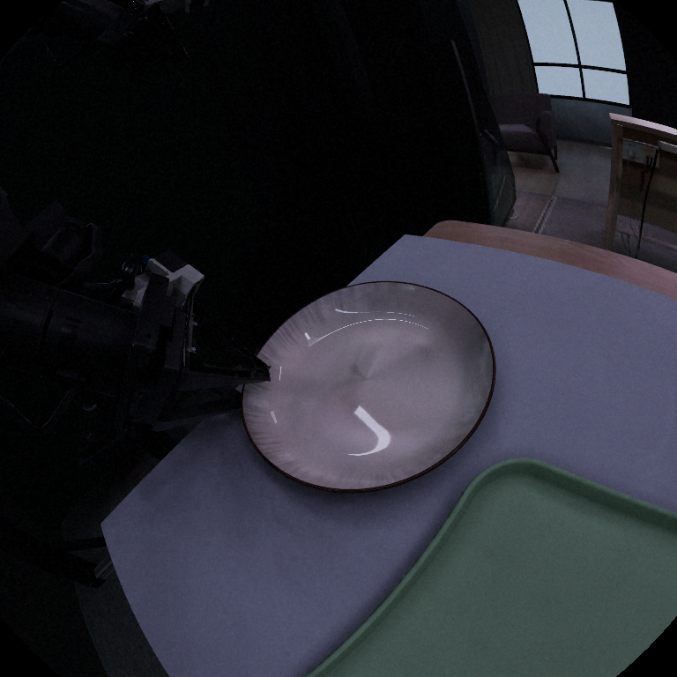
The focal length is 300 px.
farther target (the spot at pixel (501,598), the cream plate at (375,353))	the cream plate at (375,353)
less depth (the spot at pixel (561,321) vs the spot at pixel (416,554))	the spot at pixel (416,554)
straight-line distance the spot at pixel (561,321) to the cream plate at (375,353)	166 mm
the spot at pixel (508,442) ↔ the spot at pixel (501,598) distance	94 mm
